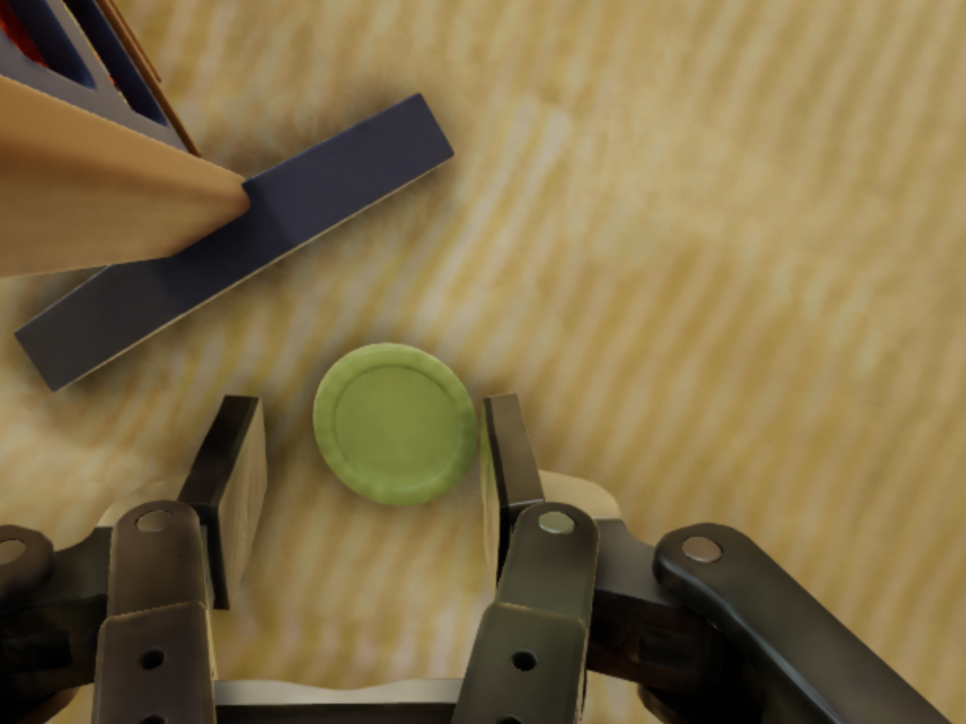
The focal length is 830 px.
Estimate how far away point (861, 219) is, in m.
0.164
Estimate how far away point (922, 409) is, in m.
0.162
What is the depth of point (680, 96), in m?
0.171
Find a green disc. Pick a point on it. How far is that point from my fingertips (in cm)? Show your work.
Where the fingertips would meet: pixel (373, 430), depth: about 16.5 cm
Green disc: pixel (418, 453), depth: about 16.6 cm
Ahead = object depth - fingertip depth = 16.6 - 16.5 = 0.1 cm
Right of the fingertips: about 0.9 cm
Down from the fingertips: about 0.5 cm
Straight-line distance = sqrt(ahead^2 + right^2 + down^2) = sqrt(0.1^2 + 0.9^2 + 0.5^2) = 1.0 cm
